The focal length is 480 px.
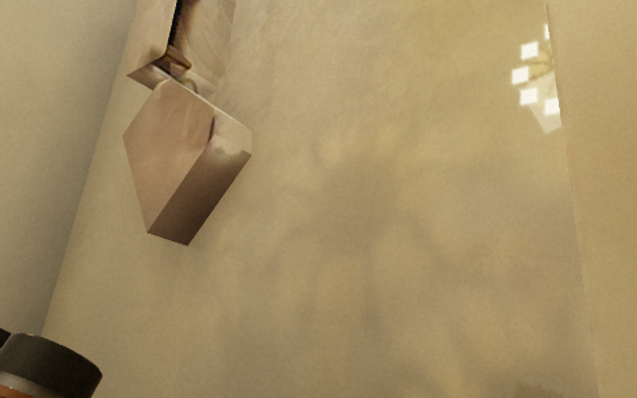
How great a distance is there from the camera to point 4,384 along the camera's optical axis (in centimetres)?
41.8

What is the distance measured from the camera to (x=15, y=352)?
43.7 centimetres

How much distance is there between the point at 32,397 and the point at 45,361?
31 millimetres

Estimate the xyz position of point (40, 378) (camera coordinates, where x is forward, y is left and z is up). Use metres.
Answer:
(0.427, 0.249, -0.160)

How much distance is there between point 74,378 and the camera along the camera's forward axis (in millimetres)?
447

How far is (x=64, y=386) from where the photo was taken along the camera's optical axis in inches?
17.23

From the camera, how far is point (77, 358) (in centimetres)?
45.2

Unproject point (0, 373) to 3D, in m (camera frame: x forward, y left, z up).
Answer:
(0.425, 0.283, -0.155)

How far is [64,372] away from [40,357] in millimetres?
25

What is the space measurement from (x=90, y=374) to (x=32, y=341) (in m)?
0.062

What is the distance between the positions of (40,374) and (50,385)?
0.044ft

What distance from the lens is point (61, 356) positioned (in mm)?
444

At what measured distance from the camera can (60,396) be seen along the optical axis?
434mm

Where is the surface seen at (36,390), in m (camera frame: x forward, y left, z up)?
(0.422, 0.249, -0.169)

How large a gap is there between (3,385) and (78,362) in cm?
6.1

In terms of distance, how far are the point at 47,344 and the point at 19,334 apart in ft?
0.108

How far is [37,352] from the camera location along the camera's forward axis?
437 millimetres

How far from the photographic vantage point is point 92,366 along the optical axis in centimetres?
46.3
